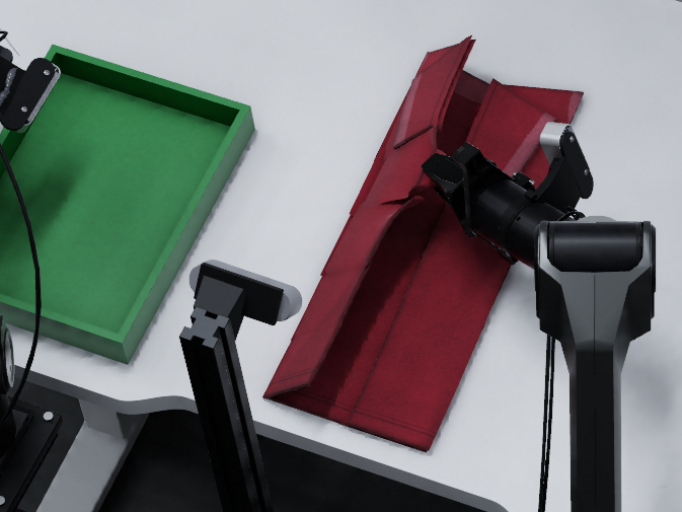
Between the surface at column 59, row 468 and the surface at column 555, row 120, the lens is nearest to the surface at column 555, row 120.
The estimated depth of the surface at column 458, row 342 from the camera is 321 cm.
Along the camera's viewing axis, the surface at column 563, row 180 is 314 cm out.
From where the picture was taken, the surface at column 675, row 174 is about 329 cm away.
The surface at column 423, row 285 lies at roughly 324 cm from the camera.
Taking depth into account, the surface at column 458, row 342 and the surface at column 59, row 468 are 94 cm apart.
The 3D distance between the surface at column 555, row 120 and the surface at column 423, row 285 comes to 22 cm.
